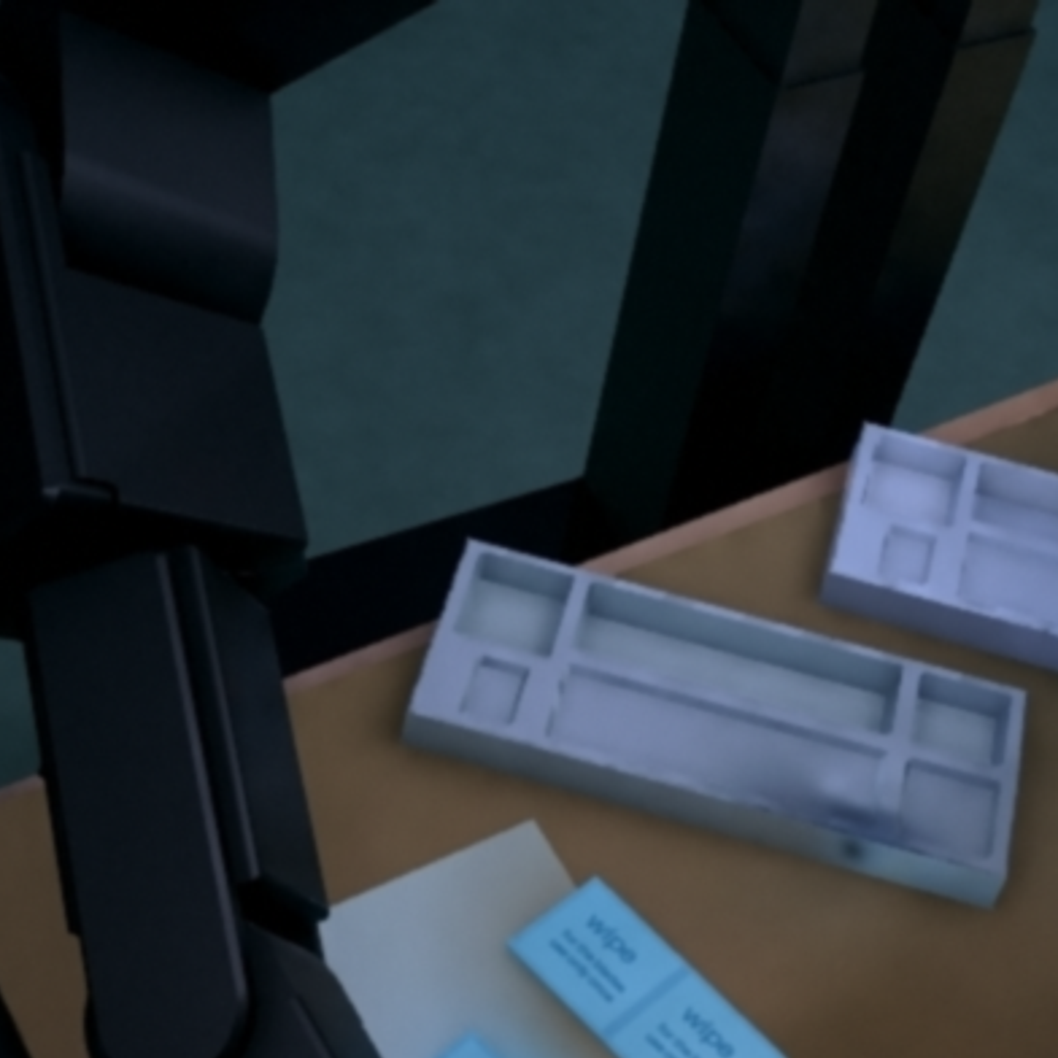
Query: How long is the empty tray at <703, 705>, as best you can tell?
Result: A ruler laid along the empty tray at <703, 705> would read about 0.250m.
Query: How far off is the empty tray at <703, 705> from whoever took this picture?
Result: By my estimate, the empty tray at <703, 705> is 0.903m from the camera.
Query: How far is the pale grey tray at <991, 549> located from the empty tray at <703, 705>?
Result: Going straight from the pale grey tray at <991, 549> to the empty tray at <703, 705> covers 0.172m.
